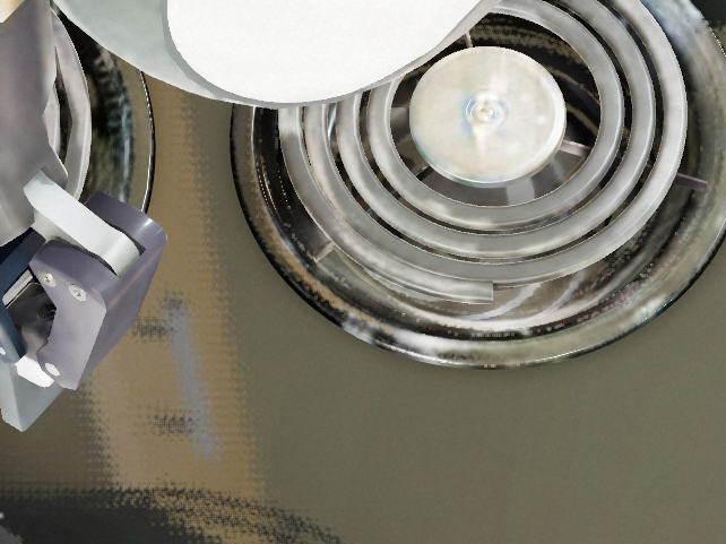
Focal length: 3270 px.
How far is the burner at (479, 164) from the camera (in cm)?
119.1
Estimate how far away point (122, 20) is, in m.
0.638
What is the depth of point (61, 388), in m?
0.918
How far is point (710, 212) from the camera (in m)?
1.174
